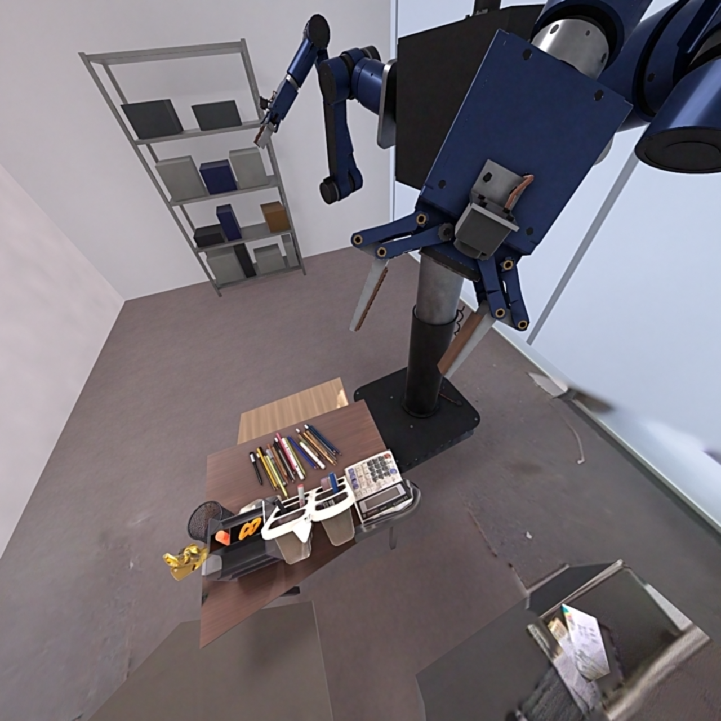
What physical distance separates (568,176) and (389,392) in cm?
128.9

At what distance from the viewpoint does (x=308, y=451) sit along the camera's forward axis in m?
0.86

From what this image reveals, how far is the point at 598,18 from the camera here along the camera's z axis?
0.13m

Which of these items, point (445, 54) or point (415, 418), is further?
point (415, 418)

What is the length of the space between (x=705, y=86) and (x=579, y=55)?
7.63 inches

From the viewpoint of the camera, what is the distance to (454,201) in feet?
0.51

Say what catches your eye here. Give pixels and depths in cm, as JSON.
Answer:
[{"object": "white pen organizer", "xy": [298, 526], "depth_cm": 52.0}, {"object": "black mesh cup", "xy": [219, 517], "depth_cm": 75.5}, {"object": "gold figurine", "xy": [196, 557], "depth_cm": 57.6}]

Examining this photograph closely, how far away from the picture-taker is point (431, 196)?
0.16 m

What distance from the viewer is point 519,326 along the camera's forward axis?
0.18 meters

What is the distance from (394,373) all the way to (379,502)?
2.767ft

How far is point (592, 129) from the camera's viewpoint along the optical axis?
138 millimetres

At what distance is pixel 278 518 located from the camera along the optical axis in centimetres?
60.5

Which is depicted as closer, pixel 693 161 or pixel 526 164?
pixel 526 164

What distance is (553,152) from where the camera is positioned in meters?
0.14

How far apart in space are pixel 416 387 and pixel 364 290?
994 millimetres

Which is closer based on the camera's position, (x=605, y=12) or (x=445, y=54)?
(x=605, y=12)

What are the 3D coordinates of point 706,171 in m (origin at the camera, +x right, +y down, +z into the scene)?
(0.336, -0.184, 0.248)

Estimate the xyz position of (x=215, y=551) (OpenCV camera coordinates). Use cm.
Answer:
(-33.0, 43.4, 57.8)
